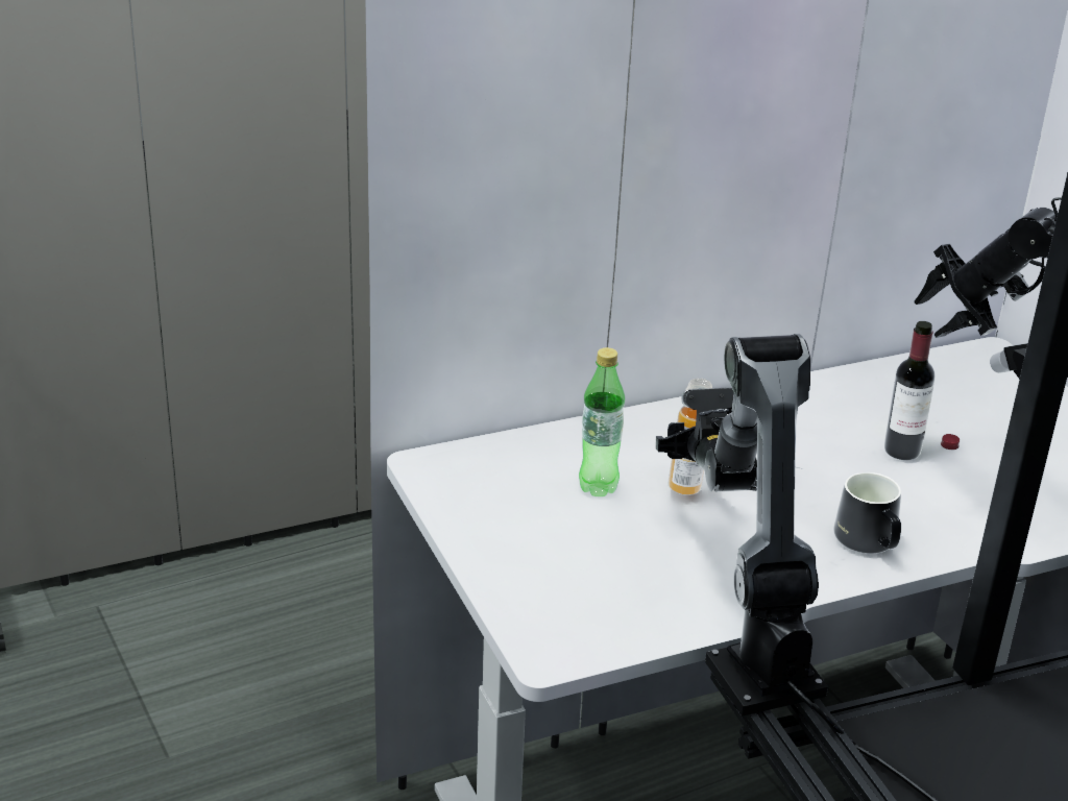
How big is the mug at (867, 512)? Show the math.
Physical span ≈ 12.3 cm
Edge pixels: (867, 472), (867, 553)
Apparent span = 553 - 472 = 81 px
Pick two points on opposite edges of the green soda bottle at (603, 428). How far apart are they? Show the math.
Physical span ≈ 6.2 cm
Edge pixels: (582, 427), (622, 430)
Apparent span = √((622 - 582)² + (430 - 427)²) = 40 px
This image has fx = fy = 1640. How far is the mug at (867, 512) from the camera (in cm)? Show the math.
Distance = focal length · physical span / apparent span = 1640 · 12.3 / 81 = 249.0 cm
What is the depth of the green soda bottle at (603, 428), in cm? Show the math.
Distance = focal length · physical span / apparent span = 1640 · 6.2 / 40 = 254.2 cm
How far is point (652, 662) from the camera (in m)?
2.22
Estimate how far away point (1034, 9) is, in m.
2.70
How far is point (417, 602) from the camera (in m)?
2.81
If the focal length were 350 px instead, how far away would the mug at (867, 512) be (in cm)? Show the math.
Distance = focal length · physical span / apparent span = 350 · 12.3 / 81 = 53.1 cm
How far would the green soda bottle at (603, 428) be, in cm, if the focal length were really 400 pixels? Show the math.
Distance = focal length · physical span / apparent span = 400 · 6.2 / 40 = 62.0 cm
